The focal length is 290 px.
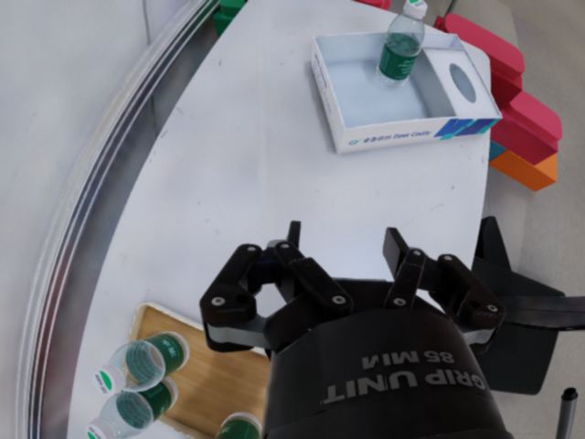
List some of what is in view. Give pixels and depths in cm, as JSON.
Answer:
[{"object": "water bottle", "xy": [171, 349], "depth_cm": 33.8}]

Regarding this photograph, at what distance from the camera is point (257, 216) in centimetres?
44.7

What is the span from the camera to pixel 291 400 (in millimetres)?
65

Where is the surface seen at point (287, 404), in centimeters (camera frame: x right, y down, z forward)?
(-0.1, 4.8, 6.4)

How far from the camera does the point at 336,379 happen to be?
61 mm

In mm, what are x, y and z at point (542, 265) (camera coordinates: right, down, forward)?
(1086, 200, 927)

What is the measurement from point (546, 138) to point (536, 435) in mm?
1333

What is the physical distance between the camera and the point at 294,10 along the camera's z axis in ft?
1.79

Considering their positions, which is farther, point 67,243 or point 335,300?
point 67,243

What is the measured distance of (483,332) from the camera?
0.357ft

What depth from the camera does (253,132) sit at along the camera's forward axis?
478 mm

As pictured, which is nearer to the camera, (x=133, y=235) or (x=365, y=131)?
(x=365, y=131)

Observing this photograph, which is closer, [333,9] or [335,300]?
[335,300]

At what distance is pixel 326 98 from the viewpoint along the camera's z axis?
0.45m

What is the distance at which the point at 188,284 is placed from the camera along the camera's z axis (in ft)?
1.40

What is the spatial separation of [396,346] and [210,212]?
418 millimetres

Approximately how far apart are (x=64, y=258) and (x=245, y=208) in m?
0.41

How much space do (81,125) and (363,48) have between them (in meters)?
0.60
